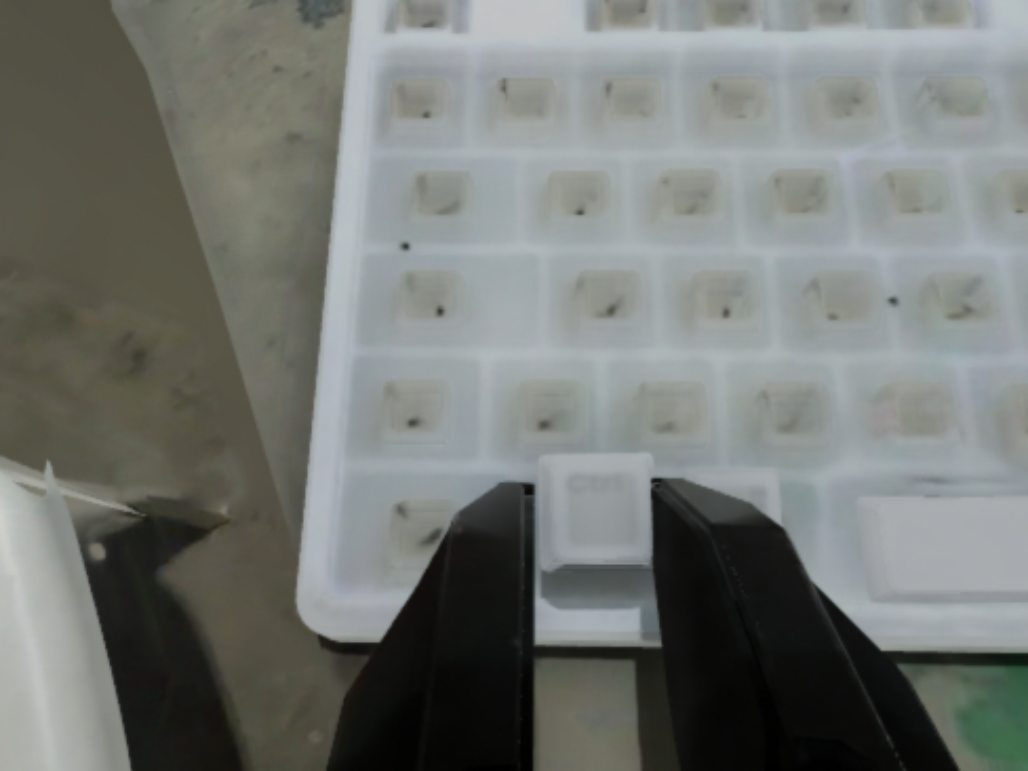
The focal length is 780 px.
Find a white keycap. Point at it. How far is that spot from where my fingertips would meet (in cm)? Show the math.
Where the fingertips would meet: pixel (598, 494), depth: about 10.8 cm
White keycap: pixel (599, 523), depth: about 10.2 cm
Forward = object depth - fingertip depth = 10.2 - 10.8 = -0.6 cm
Right of the fingertips: about 0.0 cm
Down from the fingertips: about 0.3 cm
Total distance = sqrt(forward^2 + right^2 + down^2) = sqrt((-0.6)^2 + 0.0^2 + 0.3^2) = 0.7 cm
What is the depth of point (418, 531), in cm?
12.3
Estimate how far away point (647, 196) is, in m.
0.140
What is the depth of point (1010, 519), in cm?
11.7
